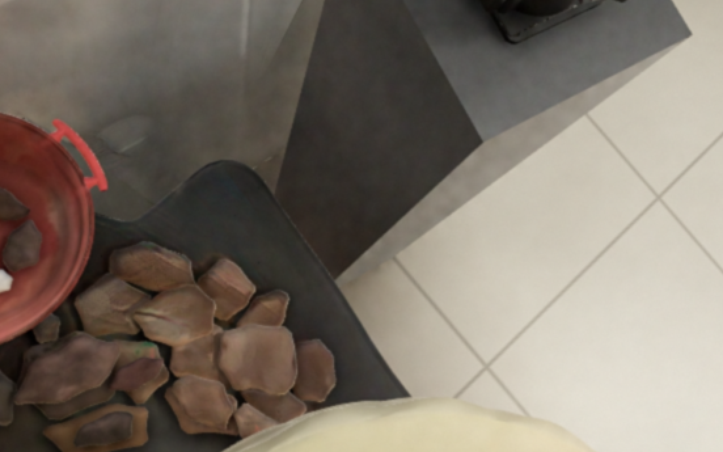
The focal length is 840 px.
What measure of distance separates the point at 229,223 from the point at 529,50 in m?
0.246

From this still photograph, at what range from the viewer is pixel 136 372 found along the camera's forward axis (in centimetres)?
52.7

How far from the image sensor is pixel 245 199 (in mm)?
577

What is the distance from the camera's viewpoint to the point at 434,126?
1.512ft

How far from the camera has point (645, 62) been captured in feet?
1.466

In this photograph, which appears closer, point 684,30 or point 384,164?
point 684,30

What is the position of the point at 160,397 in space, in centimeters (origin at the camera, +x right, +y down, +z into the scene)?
(-12.3, 10.5, 54.8)

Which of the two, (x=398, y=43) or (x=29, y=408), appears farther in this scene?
(x=29, y=408)

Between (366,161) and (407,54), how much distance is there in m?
0.187

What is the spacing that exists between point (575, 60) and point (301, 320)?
255 mm

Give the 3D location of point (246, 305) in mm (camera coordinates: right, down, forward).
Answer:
(-74, 51, 565)

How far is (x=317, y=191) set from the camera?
843 millimetres

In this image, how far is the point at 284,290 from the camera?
0.571 meters

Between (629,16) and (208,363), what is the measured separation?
0.326m

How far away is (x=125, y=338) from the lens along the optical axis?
21.70 inches

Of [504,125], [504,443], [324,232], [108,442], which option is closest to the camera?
[504,443]

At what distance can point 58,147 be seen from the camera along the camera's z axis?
52.6 cm
